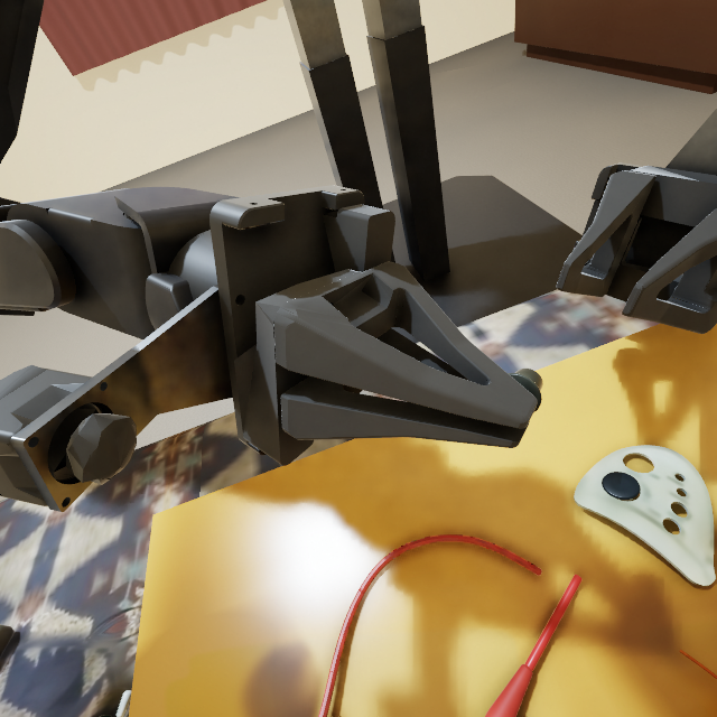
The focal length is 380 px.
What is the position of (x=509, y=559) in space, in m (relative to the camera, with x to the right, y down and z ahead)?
(0.082, 0.110, 0.209)

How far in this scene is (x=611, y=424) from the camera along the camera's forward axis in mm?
243

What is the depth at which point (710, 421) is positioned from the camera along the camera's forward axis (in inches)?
9.01

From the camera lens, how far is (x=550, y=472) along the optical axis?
0.23 meters

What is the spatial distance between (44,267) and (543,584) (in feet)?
0.96

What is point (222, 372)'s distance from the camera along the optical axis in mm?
144

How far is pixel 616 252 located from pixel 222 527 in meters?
0.30

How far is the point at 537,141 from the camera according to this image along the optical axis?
4.857 ft

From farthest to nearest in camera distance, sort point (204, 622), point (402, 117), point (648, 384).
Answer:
point (402, 117) > point (648, 384) > point (204, 622)

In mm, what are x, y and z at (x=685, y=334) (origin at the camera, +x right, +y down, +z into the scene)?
(233, -17, 272)

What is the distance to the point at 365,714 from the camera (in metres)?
0.18

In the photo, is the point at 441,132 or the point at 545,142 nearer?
the point at 545,142

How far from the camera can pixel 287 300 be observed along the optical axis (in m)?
0.12

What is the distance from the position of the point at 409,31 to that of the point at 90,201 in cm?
43.5

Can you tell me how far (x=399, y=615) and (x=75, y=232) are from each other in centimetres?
25.0

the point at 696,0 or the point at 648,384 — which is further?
the point at 696,0

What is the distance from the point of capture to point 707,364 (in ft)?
0.83
